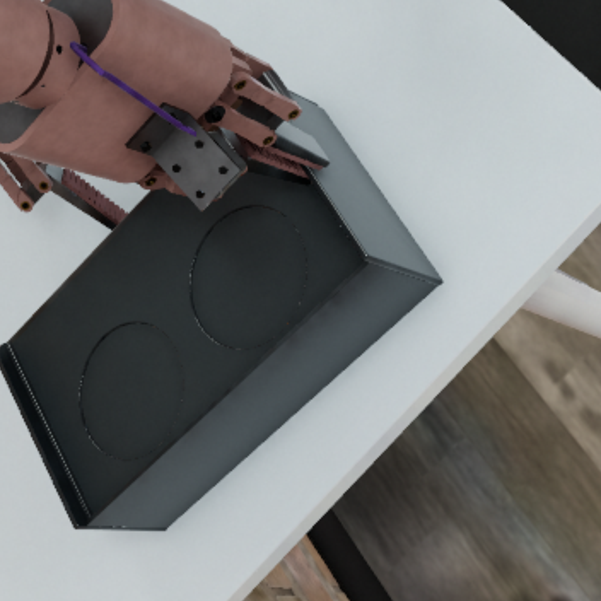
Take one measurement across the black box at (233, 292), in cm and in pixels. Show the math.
Real size ≈ 26.0 cm
Edge pixels: (44, 462), (368, 172)
Size in the image = √((368 − 44)² + (462 − 172)²) = 435 px
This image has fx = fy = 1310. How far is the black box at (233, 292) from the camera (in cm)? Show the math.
Depth = focal length × real size ÷ size in the image = 1310 × 26.0 ÷ 435 = 78.3 cm
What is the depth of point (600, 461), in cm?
144.8
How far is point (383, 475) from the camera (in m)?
1.608
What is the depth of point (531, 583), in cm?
147.5
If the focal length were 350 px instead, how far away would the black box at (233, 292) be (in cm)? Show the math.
Depth = focal length × real size ÷ size in the image = 350 × 26.0 ÷ 435 = 20.9 cm
